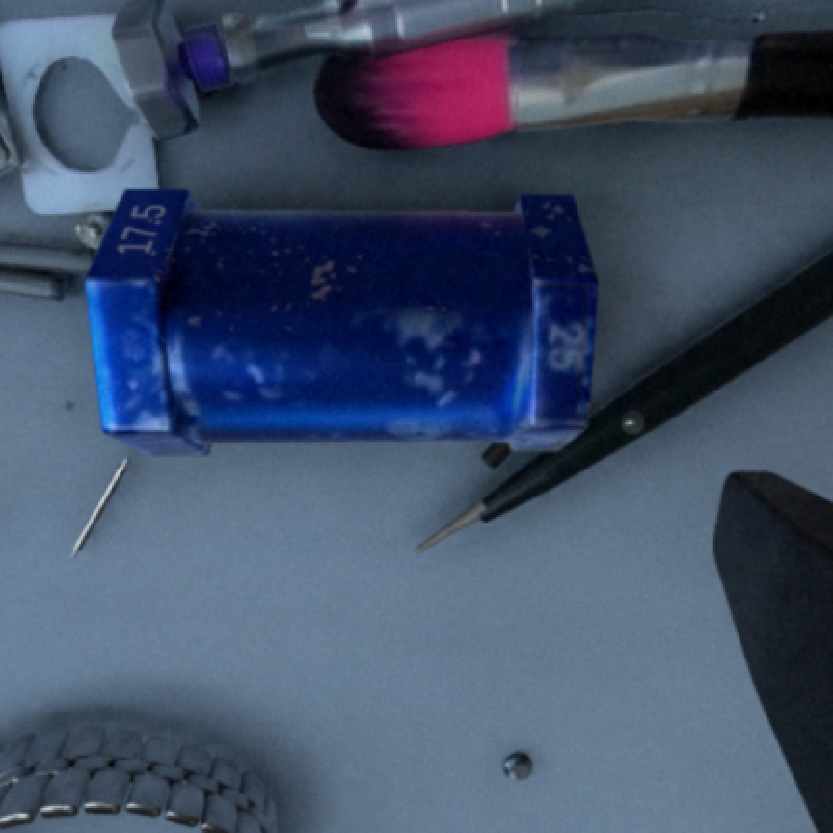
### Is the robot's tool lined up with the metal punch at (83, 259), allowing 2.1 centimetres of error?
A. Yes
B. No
B

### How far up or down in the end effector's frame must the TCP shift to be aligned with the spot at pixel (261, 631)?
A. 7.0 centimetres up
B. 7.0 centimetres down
B

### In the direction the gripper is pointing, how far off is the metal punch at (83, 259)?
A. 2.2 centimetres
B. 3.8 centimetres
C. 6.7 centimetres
C

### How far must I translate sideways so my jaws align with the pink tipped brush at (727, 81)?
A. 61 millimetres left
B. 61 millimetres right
B

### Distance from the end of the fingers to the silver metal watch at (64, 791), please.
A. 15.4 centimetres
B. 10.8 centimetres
B

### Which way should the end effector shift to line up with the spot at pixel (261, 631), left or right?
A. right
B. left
B

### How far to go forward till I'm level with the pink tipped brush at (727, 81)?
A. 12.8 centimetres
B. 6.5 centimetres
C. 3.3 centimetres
B

